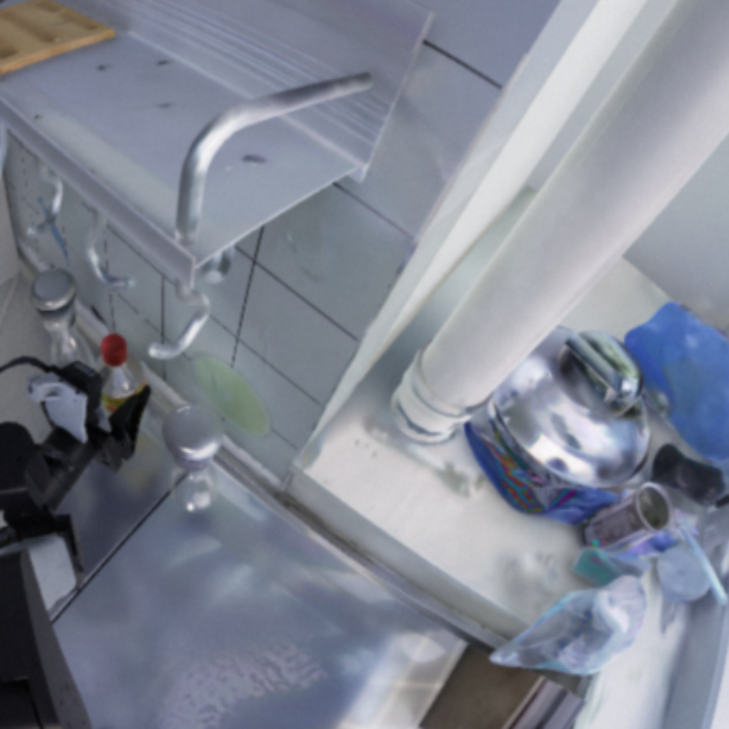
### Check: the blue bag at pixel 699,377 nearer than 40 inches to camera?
Yes.

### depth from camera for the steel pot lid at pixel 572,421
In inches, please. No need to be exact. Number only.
21

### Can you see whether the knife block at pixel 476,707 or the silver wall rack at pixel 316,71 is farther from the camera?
knife block

